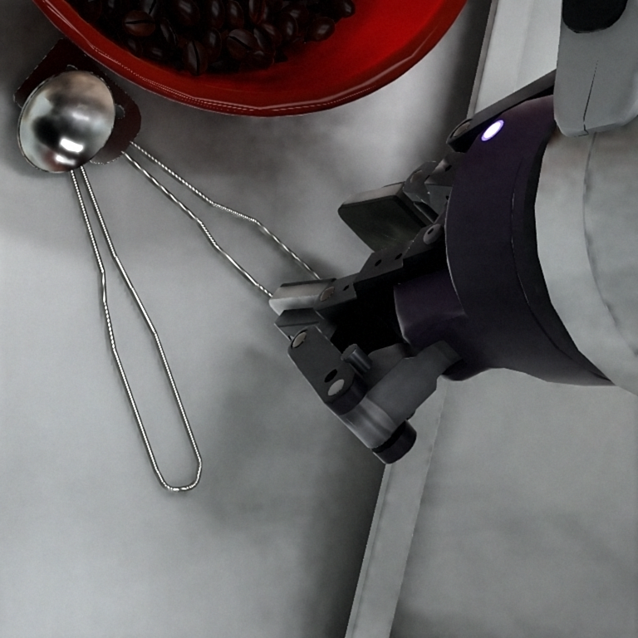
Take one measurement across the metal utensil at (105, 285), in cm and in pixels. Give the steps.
True size ≈ 11.9 cm
Endpoints: (54, 74), (148, 459)
Size in the image = √((148 − 54)² + (459 − 74)²) = 396 px
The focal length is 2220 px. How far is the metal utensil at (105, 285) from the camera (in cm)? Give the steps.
Depth = focal length × true size ÷ size in the image = 2220 × 11.9 ÷ 396 = 66.7 cm
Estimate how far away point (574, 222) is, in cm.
49.2
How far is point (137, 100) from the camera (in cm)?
69.2
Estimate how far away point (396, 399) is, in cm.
57.7
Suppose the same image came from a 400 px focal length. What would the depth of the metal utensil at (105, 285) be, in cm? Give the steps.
Depth = focal length × true size ÷ size in the image = 400 × 11.9 ÷ 396 = 12.0 cm
